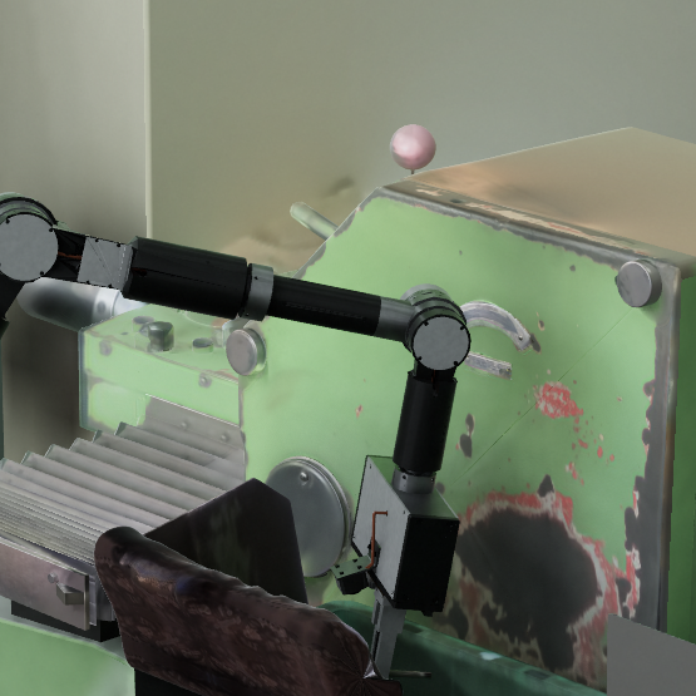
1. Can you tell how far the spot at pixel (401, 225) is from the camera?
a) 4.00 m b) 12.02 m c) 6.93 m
a)
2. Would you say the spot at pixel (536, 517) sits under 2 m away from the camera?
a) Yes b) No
b)
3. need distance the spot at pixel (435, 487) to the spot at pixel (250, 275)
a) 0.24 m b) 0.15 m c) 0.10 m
a)
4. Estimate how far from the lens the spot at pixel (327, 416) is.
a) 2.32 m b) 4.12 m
b)
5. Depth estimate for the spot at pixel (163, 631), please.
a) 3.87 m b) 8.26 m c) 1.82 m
a)
